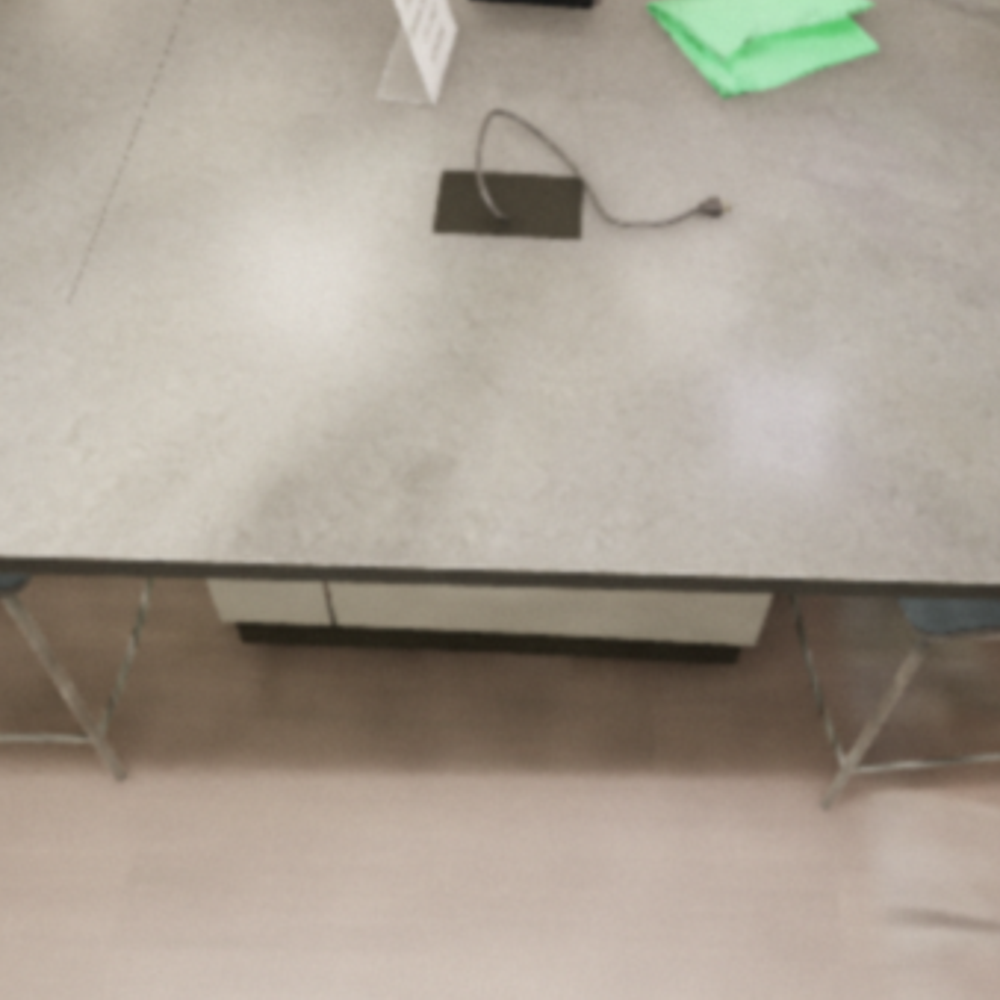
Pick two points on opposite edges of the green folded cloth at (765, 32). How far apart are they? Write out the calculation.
True size ≈ 31.7 cm
Edges: (684, 51), (869, 8)
Size in the image = sqrt((869 - 684)^2 + (51 - 8)^2) = 190 px
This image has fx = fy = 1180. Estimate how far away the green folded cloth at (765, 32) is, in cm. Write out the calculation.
Distance from the camera = focal length * true size / size in the image = 1180 * 31.7 / 190 = 196.9 cm
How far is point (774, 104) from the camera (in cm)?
184.9
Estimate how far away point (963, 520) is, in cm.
136.8
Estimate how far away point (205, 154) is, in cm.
166.3
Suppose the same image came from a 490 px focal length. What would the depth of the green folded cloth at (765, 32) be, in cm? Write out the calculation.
Distance from the camera = focal length * true size / size in the image = 490 * 31.7 / 190 = 81.8 cm
